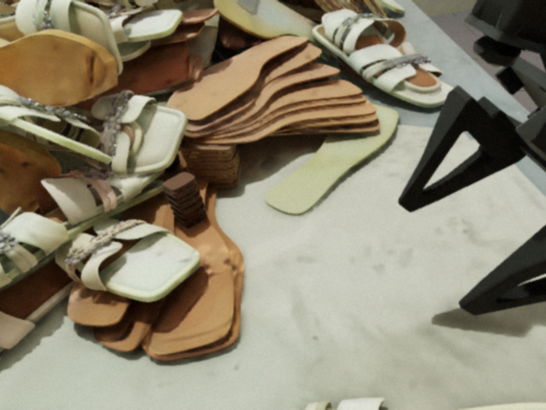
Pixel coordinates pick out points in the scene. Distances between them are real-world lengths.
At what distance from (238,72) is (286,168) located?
13.8cm

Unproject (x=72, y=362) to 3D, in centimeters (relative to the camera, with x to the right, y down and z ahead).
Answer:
(-16.4, 12.8, 32.6)

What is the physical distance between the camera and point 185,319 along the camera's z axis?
33.4cm

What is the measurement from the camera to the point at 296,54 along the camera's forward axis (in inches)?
22.16

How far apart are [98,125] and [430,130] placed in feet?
1.247

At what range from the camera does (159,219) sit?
414 millimetres

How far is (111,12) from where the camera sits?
18.49 inches

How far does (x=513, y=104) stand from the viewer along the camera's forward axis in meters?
0.519

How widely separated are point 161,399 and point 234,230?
0.568 ft

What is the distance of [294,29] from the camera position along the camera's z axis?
2.077 ft

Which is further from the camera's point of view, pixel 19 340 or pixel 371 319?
pixel 19 340

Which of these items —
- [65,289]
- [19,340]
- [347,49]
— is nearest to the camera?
[19,340]

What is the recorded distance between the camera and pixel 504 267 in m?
0.195

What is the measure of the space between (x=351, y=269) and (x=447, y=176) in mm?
122

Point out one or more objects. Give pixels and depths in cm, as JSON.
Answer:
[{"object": "pale green sole", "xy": [302, 200], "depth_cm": 42.9}, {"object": "sandal", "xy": [346, 33], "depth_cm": 62.2}]

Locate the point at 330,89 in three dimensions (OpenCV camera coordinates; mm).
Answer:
(73, -148, 528)

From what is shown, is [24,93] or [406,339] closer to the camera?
[406,339]

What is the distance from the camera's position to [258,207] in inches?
17.20
